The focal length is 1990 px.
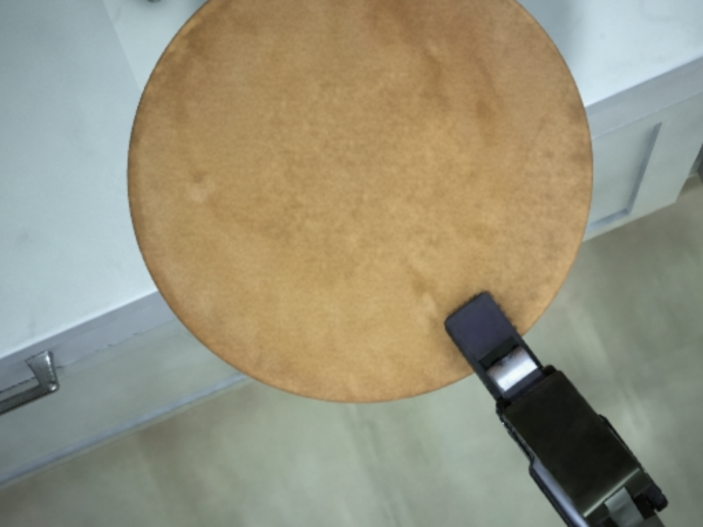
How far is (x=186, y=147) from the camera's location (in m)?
0.792

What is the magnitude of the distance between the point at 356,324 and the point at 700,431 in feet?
5.059

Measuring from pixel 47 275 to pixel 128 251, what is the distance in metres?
0.059

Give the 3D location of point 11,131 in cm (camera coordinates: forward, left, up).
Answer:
(139.6, 23.8, 9.3)

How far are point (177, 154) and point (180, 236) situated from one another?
33 millimetres

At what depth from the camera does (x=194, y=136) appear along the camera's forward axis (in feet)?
2.599

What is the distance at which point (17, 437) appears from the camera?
6.306ft

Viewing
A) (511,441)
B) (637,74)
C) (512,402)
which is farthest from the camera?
(511,441)

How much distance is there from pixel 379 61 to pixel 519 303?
11.2 cm

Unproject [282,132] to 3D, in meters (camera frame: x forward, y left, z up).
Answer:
(0.790, 0.028, 0.052)

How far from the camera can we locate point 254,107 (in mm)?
792

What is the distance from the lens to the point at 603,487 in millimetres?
703

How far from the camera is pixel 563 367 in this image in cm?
228.1

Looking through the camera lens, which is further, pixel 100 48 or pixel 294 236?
pixel 100 48

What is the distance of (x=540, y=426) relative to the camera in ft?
2.389

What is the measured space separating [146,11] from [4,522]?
3.452 feet

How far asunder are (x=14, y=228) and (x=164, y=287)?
2.042 feet

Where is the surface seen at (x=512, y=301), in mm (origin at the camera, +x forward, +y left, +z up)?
(775, -63, -15)

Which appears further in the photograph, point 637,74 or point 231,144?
point 637,74

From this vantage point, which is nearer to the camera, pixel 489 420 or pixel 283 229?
pixel 283 229

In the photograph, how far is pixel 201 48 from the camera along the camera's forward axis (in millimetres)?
797

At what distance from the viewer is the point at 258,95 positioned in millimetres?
793

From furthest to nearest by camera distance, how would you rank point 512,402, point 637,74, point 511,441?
point 511,441, point 637,74, point 512,402
